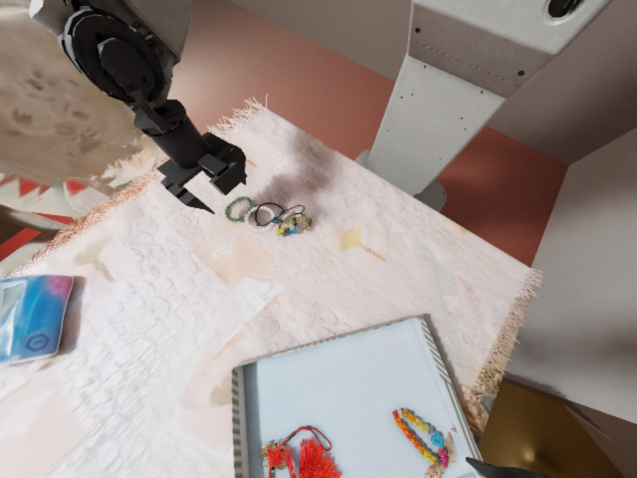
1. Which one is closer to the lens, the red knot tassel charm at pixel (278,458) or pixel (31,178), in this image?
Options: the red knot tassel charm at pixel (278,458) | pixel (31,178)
the red knot tassel charm at pixel (278,458)
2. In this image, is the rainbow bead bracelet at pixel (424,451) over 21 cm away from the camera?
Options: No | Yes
Yes
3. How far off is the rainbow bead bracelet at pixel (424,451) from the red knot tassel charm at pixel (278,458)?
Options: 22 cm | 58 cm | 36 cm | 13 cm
22 cm
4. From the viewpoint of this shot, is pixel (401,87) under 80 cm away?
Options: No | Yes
Yes
